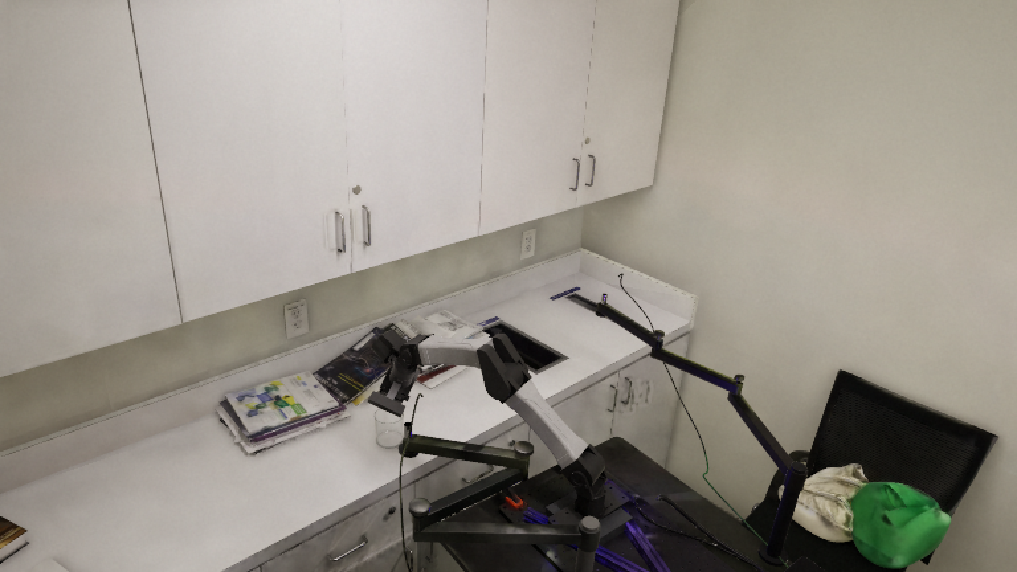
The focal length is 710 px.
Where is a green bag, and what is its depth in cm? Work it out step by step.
Location: (882, 531)
Edges: (862, 554), (924, 492)
Size in pixels = sqrt((924 - 862)^2 + (554 - 492)^2) = 88 px
True size ≈ 26.4 cm
Distance from the camera = focal length * true size / size in pixels = 710 * 26.4 / 88 = 213.0 cm
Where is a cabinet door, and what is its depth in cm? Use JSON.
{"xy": [519, 160], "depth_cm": 218.0}
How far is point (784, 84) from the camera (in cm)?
227.6
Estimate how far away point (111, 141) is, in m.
1.373
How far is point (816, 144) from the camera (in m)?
2.254
